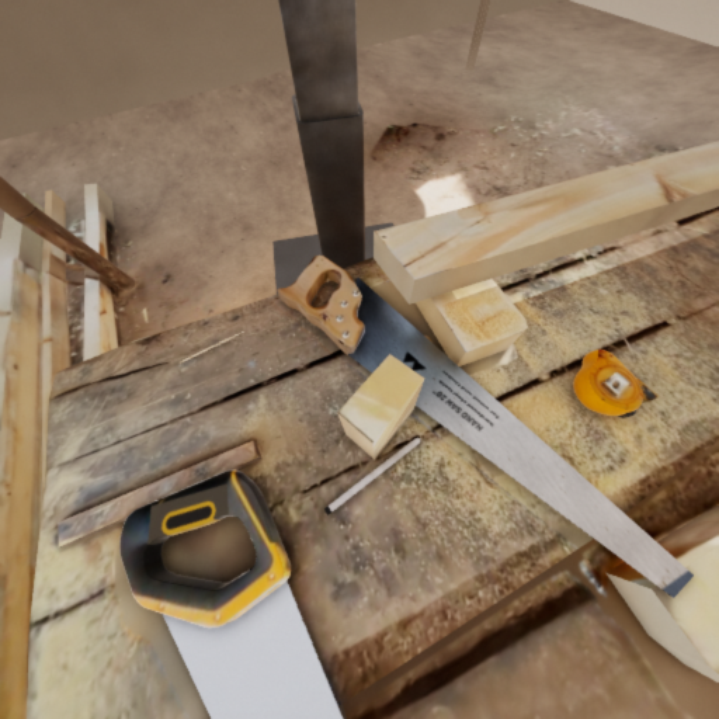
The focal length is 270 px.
| camera distance difference the spot at (448,360) vs the pencil located at (329,507) | 2.6 in. |
| the small pale offcut block located at (384,412)-to-pale wooden block located at (490,315) depth gap | 4.2 in. |
| camera depth of the orange tape measure located at (619,388) | 12.5 in. |
| depth to the hand saw located at (513,451) | 12.0 in. |
| lens-to-spot at (354,295) distance | 16.1 in. |
